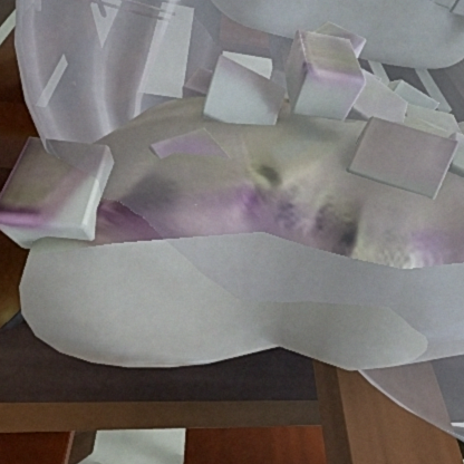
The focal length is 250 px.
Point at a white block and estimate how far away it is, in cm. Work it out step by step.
Pixel: (44, 183)
Edges: (7, 180), (94, 225)
Size in the image = sqrt((94 - 7)^2 + (225 - 180)^2) = 98 px
Real size ≈ 2.7 cm
Depth = focal length * real size / size in the image = 250 * 2.7 / 98 = 6.9 cm
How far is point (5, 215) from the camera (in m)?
0.07
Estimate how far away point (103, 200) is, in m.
0.08
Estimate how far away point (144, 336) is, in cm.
8.7
